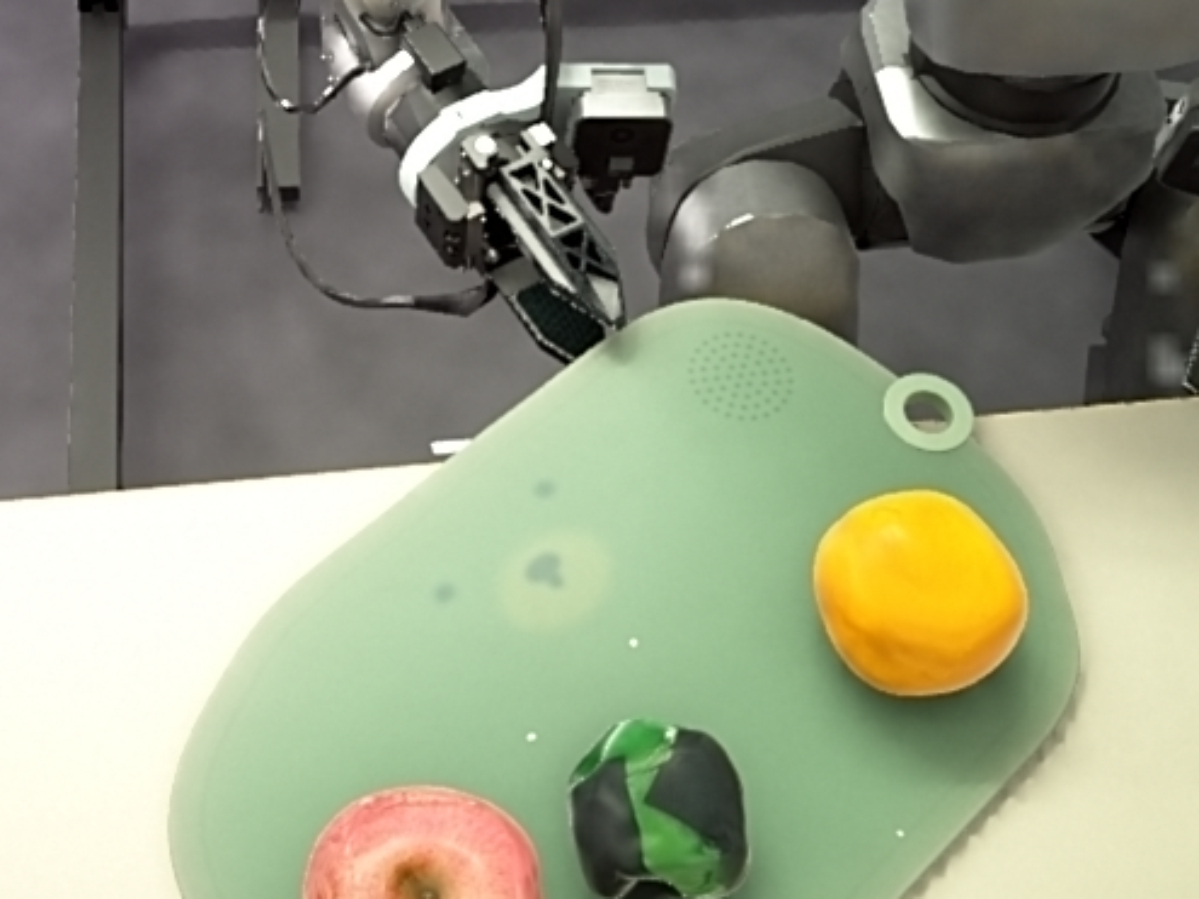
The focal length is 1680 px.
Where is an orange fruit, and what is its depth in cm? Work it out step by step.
Pixel: (962, 607)
Edge pixels: (859, 506), (975, 680)
Apparent size = √((975 − 859)² + (680 − 506)²) = 209 px
True size ≈ 6.5 cm
Distance = focal length × true size ÷ apparent size = 1680 × 6.5 ÷ 209 = 52.2 cm
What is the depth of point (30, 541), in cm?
61.2
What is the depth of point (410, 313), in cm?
161.8
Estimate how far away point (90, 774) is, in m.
0.563
